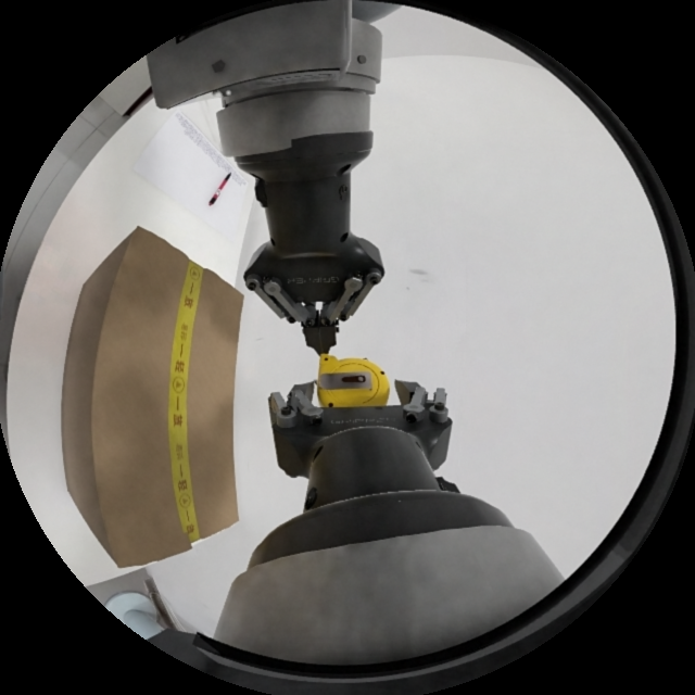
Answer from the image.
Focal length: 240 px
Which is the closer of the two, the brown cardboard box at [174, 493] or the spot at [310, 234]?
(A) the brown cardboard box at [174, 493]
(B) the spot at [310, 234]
(B) the spot at [310, 234]
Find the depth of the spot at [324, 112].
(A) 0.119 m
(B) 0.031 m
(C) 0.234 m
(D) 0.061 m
(D) 0.061 m
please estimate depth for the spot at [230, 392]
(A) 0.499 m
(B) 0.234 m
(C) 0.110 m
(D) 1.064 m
(B) 0.234 m
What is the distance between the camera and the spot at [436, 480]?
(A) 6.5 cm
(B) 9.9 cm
(A) 6.5 cm
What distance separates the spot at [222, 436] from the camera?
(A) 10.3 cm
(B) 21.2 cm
(B) 21.2 cm
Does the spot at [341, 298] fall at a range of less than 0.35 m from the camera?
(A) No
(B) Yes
(B) Yes
